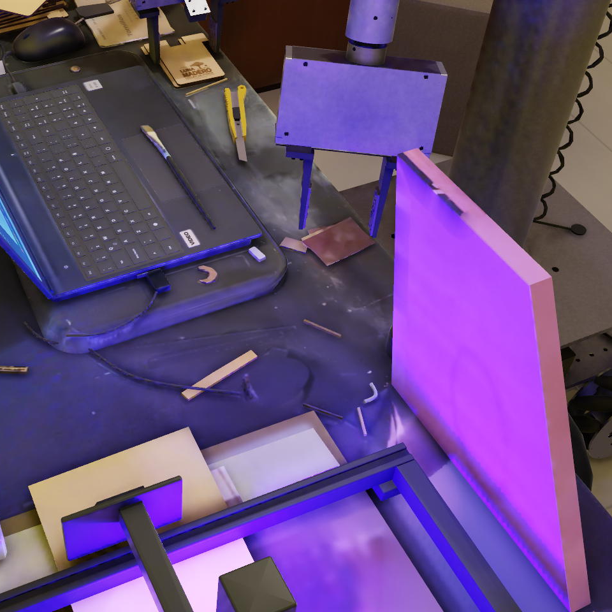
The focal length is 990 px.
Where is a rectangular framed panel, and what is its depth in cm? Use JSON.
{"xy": [305, 568], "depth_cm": 82.9}
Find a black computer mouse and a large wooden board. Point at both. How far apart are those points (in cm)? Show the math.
Black computer mouse: pixel (48, 46), depth ≈ 133.4 cm
Large wooden board: pixel (471, 275), depth ≈ 79.0 cm
Difference across the image ≈ 53.2 cm
Depth difference = 133.4 − 79.0 = 54.4 cm
Straight-line distance = √(difference across the image² + depth difference²) = √(53.2² + 54.4²) = 76.1 cm
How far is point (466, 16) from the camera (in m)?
2.17
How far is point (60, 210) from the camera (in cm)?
109.0
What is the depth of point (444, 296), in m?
0.84
